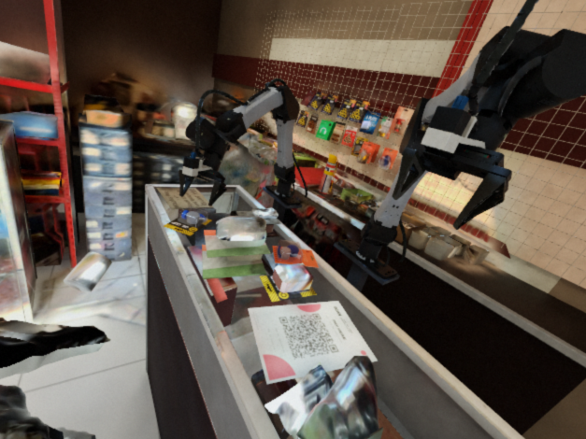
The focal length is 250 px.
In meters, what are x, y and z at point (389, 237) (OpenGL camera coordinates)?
(0.275, -0.053, -0.724)

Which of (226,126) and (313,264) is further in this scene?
(226,126)

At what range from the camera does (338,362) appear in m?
0.460

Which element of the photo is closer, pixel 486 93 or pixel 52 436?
pixel 486 93

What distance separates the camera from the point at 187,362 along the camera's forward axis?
24.98 inches

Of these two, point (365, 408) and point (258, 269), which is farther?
point (258, 269)

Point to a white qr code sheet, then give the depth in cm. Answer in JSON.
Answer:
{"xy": [293, 355], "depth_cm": 45.1}

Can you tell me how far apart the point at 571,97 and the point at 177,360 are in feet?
3.091

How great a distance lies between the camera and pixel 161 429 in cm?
109.7

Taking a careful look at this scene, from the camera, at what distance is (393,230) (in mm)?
709

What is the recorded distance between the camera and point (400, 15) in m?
1.421

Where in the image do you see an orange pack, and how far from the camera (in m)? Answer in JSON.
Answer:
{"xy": [385, 163], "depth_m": 1.496}

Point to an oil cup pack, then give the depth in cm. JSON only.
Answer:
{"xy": [183, 225], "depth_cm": 74.6}

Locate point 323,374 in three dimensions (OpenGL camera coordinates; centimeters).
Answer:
(4.8, -24.2, -39.8)

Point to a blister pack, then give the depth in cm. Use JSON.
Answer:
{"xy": [241, 243], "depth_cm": 59.0}

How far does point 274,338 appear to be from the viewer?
47.3 cm

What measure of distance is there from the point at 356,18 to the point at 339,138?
74.9cm

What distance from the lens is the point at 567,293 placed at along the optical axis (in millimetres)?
1054

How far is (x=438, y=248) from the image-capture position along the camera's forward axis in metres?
1.131

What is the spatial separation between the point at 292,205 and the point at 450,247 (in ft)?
2.363

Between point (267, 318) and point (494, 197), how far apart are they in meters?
0.430
